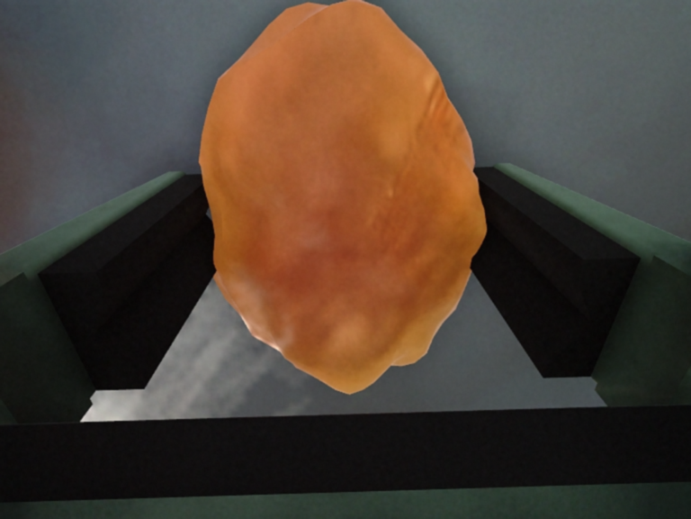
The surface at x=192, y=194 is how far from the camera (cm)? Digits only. 7.5
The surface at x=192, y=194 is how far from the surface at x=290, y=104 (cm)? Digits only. 2.8
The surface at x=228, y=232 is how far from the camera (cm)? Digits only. 8.0
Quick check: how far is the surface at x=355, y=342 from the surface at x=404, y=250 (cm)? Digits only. 2.7
